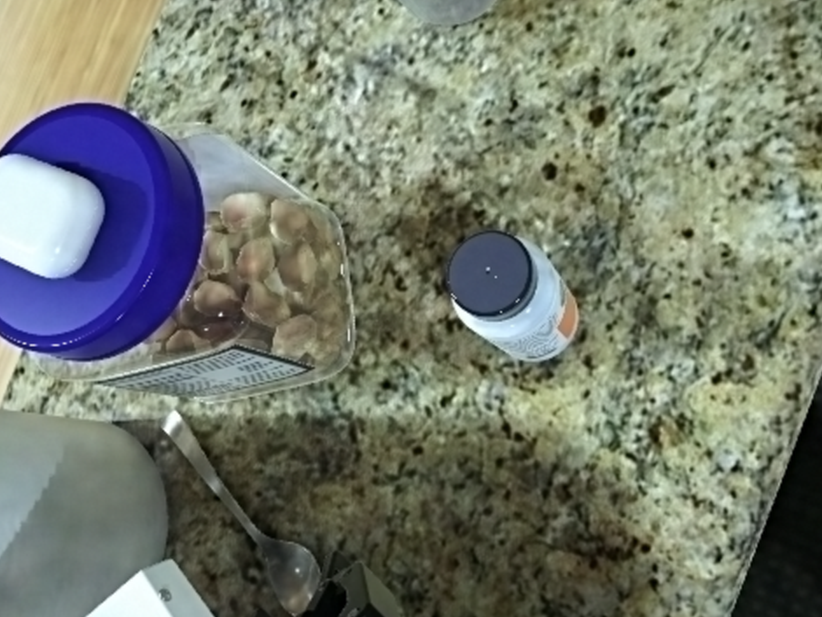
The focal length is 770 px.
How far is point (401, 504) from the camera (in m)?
0.448
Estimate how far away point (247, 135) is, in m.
0.523
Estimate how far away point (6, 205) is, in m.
0.316
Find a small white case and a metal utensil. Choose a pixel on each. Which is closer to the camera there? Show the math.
Small white case: at (67, 207), depth ≈ 30.8 cm
Metal utensil: at (285, 561), depth ≈ 46.3 cm
Depths: 30.8 < 46.3
Answer: small white case
